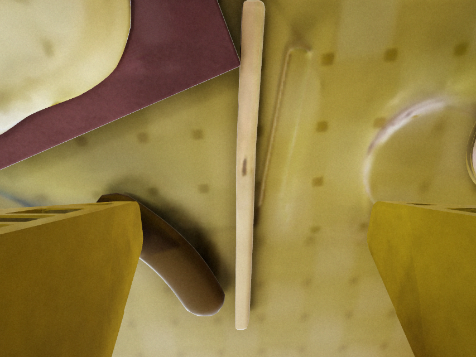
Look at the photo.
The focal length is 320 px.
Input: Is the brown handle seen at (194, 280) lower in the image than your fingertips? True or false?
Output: True.
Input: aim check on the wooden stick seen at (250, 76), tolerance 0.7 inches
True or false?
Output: False.
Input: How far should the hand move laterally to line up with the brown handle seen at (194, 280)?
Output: Left by 0.9 inches.
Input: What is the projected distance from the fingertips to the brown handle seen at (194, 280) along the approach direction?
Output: 1.0 inches.
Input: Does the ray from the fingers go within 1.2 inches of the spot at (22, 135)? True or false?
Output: False.
